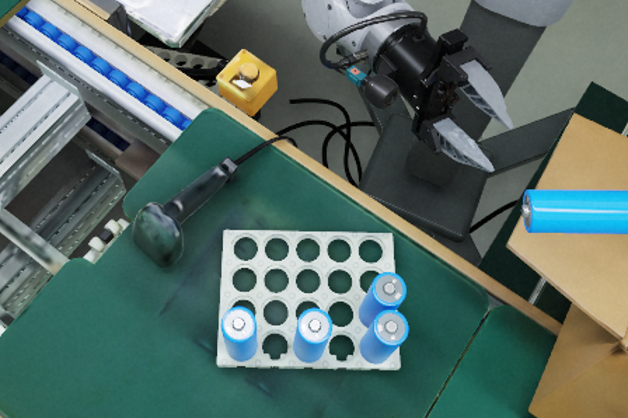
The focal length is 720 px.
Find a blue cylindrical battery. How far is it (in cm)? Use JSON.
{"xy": [553, 219], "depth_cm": 65.1}
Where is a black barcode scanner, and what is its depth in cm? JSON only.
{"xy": [163, 227], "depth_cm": 93.3}
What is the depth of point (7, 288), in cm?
144.2
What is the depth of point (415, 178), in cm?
174.1
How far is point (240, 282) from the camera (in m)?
0.975
